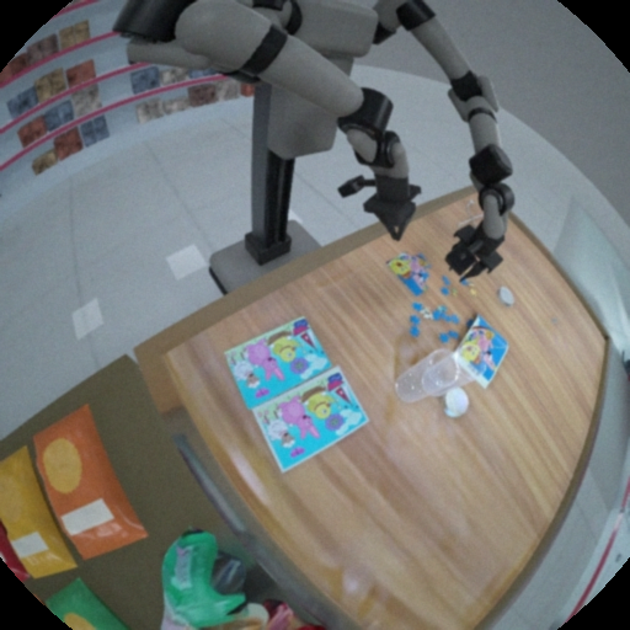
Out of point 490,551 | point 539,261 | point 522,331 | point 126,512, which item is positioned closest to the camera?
point 126,512

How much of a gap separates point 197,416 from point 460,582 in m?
0.553

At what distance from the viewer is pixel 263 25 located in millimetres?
146

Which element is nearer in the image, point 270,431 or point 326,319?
point 270,431

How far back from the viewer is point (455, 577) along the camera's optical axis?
0.274m

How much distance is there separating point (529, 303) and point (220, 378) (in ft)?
2.631

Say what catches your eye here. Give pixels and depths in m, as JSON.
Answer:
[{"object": "printed picture card", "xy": [310, 404], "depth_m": 0.405}, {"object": "snack bag", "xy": [195, 551], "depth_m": 0.246}, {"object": "clear plastic jar", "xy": [431, 373], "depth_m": 0.337}]

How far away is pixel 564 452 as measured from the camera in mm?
410

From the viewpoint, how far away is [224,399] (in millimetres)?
388

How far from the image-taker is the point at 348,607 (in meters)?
0.245

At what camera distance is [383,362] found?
18.12 inches

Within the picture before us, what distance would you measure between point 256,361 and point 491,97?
71.7cm

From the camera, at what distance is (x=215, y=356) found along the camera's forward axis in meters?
0.418

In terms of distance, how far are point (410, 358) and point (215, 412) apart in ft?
1.125

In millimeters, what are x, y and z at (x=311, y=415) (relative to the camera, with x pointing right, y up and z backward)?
(-5, -152, -397)

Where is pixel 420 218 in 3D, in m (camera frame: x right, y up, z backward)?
(0.290, 0.266, -0.685)

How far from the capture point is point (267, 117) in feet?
1.920
